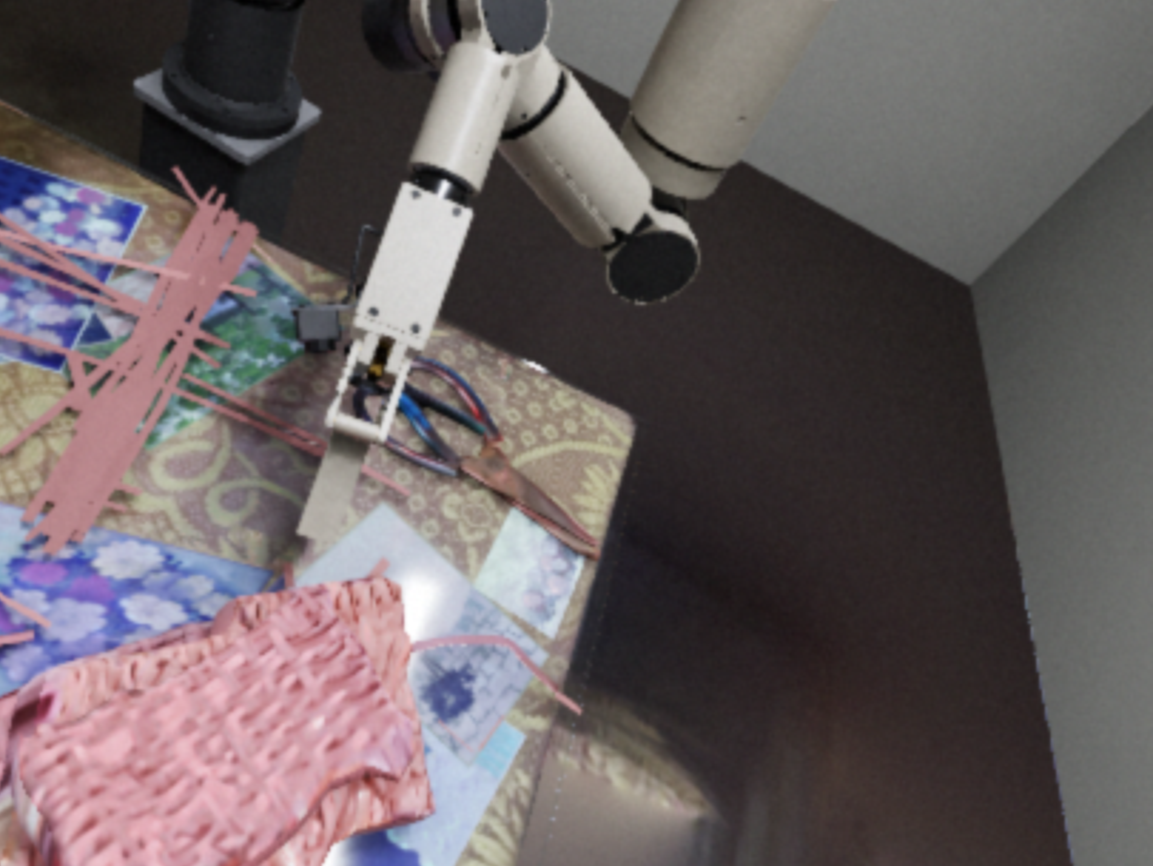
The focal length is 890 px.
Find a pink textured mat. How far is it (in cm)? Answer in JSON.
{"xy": [112, 776], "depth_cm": 40.1}
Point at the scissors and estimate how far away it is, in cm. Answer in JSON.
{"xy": [508, 477], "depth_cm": 67.3}
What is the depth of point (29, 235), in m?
0.629
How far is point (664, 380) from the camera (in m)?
2.068
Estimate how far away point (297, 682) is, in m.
0.466
